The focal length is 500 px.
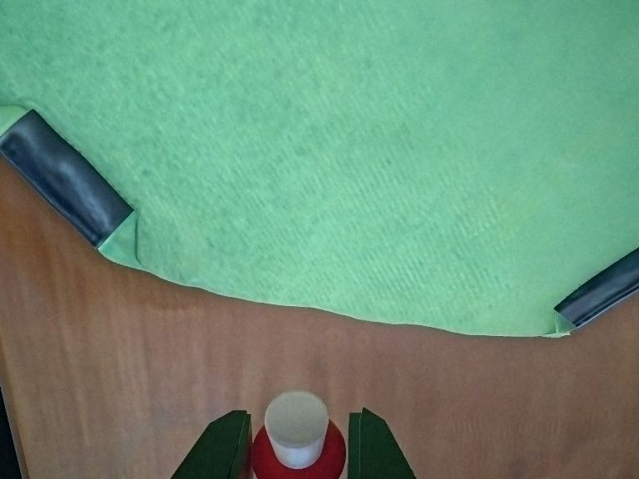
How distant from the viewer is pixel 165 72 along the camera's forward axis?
7.04 inches

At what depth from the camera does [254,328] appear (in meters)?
0.22

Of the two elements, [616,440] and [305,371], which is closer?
[305,371]

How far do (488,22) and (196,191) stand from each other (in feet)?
0.40

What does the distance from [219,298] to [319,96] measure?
3.62 inches

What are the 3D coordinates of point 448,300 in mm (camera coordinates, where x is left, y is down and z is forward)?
(-55, 26, 214)

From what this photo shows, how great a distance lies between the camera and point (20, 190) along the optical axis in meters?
0.19

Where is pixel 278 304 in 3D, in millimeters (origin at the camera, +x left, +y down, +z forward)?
(17, 27, 211)

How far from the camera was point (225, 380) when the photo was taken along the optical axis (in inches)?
8.85

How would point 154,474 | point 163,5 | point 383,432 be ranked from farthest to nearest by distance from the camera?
point 154,474
point 163,5
point 383,432

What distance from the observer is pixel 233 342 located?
8.60 inches

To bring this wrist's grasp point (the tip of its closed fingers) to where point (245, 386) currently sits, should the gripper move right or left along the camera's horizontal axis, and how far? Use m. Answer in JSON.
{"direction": "left", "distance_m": 0.027}

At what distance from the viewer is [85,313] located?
0.21m

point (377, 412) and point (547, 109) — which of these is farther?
point (377, 412)

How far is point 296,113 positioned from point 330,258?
2.32 inches

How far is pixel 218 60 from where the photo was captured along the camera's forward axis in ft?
0.58

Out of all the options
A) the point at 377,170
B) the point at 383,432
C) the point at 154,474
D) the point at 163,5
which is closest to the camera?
the point at 383,432

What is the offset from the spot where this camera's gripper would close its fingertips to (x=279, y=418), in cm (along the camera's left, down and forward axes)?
(0.4, -1.2, -2.3)

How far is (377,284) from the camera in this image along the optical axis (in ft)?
0.69

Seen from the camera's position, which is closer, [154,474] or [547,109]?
[547,109]

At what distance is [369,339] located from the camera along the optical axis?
221mm

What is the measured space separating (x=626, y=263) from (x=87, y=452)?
0.25 meters

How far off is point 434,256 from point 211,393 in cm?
11.6

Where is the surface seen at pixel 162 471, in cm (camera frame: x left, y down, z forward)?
(7.5, 11.0, 24.0)

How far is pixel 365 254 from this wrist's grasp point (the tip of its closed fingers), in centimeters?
7.9

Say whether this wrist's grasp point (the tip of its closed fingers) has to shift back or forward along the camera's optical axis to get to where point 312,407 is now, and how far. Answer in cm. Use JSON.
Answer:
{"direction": "back", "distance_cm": 2.0}

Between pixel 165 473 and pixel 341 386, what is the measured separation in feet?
0.31
